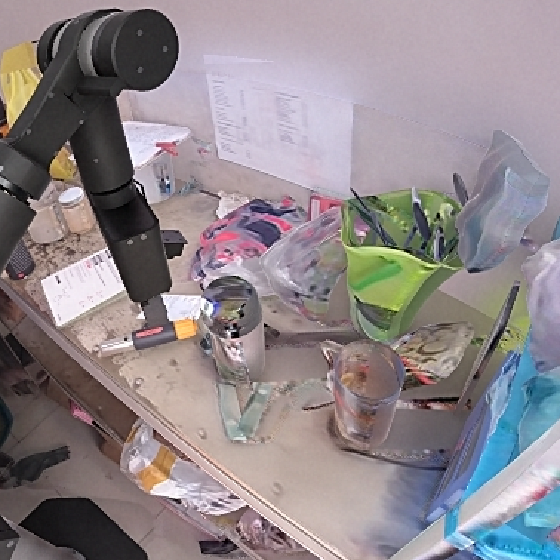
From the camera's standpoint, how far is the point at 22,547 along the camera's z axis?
2.272ft

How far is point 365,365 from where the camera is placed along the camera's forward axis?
492mm

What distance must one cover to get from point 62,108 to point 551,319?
1.353 ft

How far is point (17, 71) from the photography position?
90.6 cm

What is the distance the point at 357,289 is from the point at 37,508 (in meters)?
1.246

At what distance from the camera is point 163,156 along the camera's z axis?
84.4 cm

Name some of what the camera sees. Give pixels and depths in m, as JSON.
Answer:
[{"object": "clear bag", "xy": [285, 264], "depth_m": 0.642}, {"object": "clear cylindrical container", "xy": [360, 375], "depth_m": 0.506}]

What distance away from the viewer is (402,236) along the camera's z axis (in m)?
0.618

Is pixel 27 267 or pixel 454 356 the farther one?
pixel 27 267

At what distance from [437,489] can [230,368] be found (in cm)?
30.2

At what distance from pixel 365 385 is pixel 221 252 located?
350mm

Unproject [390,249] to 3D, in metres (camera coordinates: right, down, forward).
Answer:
(0.129, -0.037, 0.501)

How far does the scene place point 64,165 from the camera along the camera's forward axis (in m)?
1.004

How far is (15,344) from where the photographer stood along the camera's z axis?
1447 mm

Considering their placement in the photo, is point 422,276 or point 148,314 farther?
point 422,276

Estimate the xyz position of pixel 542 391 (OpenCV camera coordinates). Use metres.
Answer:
(0.206, 0.077, 0.288)

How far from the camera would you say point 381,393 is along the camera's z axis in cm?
51.1

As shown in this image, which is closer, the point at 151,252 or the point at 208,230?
the point at 151,252
